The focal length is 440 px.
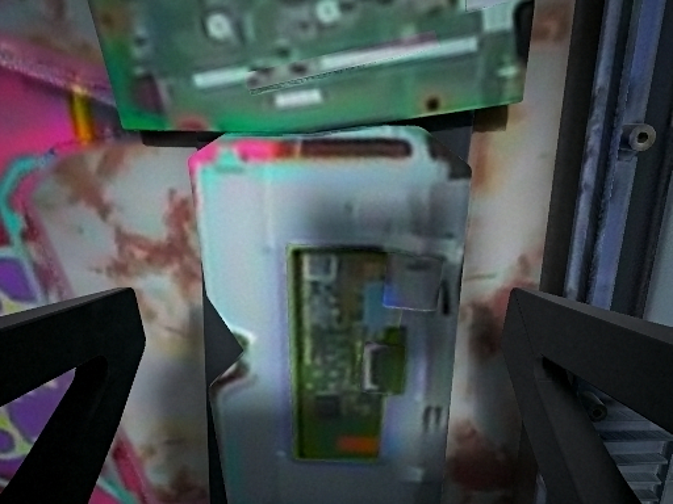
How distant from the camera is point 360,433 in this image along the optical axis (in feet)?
0.404

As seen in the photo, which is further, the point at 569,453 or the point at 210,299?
the point at 210,299

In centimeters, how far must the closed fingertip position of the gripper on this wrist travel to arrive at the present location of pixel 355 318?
2.4

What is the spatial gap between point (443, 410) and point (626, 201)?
0.069 meters

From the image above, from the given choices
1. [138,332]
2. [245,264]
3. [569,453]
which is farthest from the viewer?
[245,264]

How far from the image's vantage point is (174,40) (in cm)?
9.5

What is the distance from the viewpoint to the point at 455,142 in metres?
0.107

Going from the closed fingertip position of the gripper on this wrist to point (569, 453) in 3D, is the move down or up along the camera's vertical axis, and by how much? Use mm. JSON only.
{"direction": "down", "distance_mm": 19}

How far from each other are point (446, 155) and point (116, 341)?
0.080 m

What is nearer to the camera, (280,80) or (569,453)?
(569,453)

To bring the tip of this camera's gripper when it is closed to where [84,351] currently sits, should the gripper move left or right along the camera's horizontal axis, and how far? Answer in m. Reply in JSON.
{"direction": "left", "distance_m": 0.038}

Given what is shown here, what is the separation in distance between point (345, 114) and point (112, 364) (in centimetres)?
6.9

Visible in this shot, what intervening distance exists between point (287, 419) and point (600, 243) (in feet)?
0.297

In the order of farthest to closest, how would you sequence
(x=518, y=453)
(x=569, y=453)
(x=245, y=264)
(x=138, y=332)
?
(x=518, y=453) → (x=245, y=264) → (x=138, y=332) → (x=569, y=453)

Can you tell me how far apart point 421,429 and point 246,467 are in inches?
2.06

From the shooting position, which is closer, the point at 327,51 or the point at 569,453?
the point at 569,453

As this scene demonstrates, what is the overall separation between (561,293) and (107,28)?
122mm

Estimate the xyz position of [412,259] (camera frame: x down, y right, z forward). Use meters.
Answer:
(0.002, 0.018, 0.107)

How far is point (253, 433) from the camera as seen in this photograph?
12.5 cm

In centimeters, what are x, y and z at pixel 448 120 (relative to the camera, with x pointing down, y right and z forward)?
(-3.2, 2.7, 10.5)

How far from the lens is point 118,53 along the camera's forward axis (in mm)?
96

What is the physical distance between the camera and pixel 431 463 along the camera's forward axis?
12.5 cm

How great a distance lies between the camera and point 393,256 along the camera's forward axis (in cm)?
10.7

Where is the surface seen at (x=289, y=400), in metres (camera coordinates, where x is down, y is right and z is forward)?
(0.042, -0.013, 0.122)

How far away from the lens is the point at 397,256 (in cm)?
10.7

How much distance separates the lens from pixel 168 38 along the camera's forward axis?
0.311 feet

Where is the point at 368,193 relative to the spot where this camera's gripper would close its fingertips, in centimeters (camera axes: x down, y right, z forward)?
(-2.7, 1.1, 1.4)
